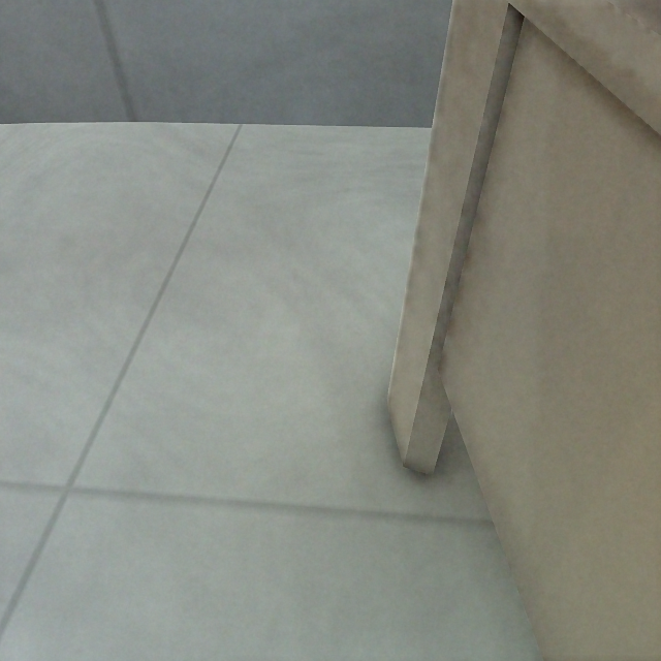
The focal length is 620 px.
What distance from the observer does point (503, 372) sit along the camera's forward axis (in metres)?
0.17

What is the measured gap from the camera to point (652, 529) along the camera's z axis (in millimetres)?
111

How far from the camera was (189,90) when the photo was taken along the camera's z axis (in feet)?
1.79

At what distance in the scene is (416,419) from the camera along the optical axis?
0.26m

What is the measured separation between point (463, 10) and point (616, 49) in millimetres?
83

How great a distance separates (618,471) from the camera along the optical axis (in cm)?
12.0

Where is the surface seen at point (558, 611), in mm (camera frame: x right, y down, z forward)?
(55, 68, 150)

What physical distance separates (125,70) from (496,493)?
0.50 m

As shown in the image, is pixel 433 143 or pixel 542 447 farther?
pixel 433 143

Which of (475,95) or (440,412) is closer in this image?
(475,95)

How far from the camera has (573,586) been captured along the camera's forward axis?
0.464ft

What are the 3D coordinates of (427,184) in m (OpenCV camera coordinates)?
(0.034, -0.051, 0.217)

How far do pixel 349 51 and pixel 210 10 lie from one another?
0.12 metres

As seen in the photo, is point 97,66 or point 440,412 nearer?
point 440,412

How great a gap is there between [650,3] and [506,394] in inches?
3.96

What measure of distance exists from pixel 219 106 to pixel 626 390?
50.9 cm

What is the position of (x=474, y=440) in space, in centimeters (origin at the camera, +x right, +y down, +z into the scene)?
(4.6, 3.5, 20.0)

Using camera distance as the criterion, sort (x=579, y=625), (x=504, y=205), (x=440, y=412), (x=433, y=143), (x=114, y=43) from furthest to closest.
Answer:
(x=114, y=43) > (x=440, y=412) > (x=433, y=143) > (x=504, y=205) > (x=579, y=625)

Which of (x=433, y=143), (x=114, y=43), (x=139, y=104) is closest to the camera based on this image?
(x=433, y=143)

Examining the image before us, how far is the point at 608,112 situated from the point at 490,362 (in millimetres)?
84

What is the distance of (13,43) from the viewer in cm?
53.5

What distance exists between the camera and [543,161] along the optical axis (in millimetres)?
140

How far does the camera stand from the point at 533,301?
0.15 m
